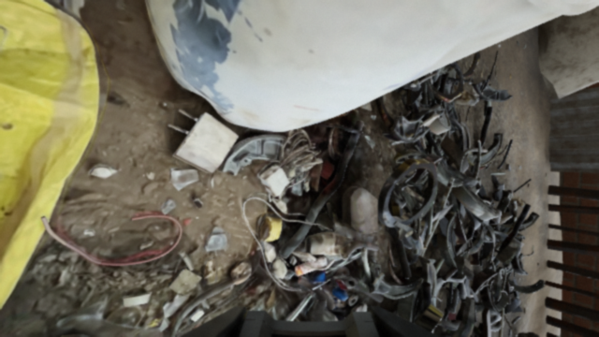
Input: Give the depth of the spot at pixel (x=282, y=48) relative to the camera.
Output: 133 millimetres
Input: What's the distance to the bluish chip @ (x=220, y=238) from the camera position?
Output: 314 millimetres
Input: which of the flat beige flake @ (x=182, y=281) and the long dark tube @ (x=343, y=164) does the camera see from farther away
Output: the long dark tube
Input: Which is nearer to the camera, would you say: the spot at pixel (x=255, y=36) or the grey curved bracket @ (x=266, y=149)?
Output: the spot at pixel (x=255, y=36)
